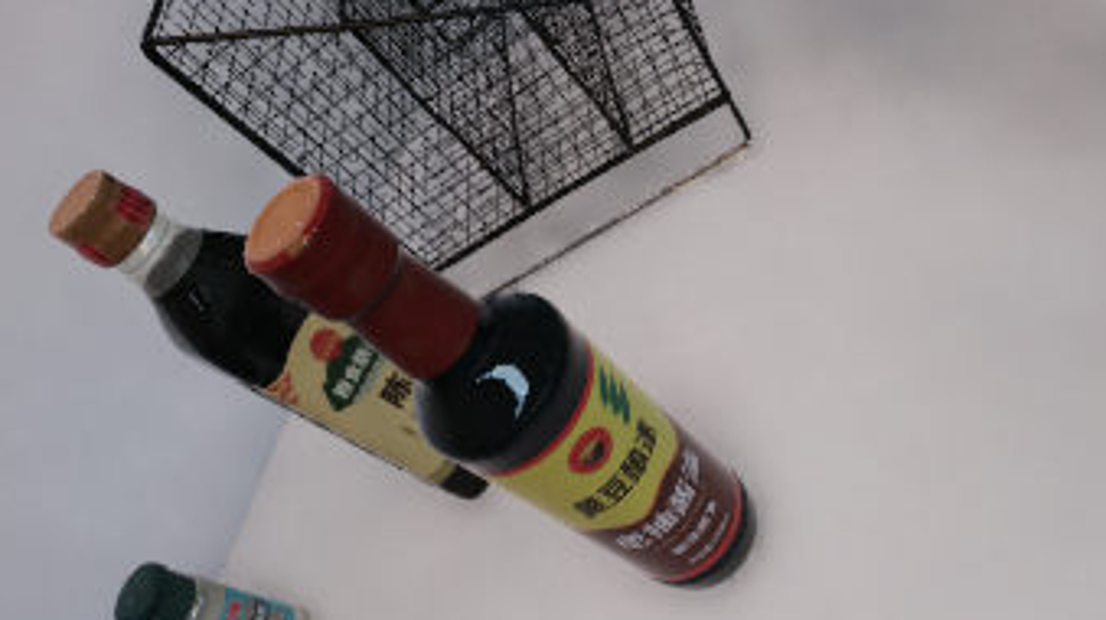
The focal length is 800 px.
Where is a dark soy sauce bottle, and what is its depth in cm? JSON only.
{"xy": [637, 474], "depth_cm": 29.0}
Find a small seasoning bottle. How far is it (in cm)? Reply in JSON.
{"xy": [135, 608], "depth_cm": 42.1}
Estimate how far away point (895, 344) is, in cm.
38.2
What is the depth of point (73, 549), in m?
0.494
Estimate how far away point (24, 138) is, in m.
0.480
